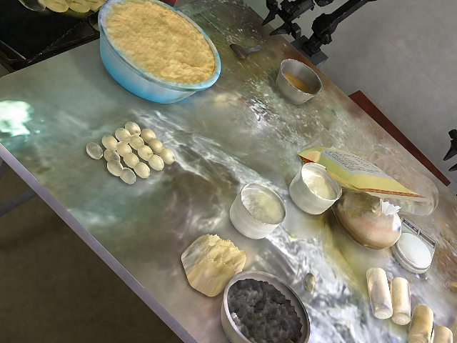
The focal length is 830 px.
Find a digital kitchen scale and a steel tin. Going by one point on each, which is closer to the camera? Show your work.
Digital kitchen scale: at (418, 256), depth ≈ 276.8 cm
Steel tin: at (263, 211), depth ≈ 245.5 cm
Depths: 245.5 < 276.8
Closer to the camera: steel tin
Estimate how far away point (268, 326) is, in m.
2.20
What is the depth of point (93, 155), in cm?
234.9
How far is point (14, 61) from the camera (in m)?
2.50
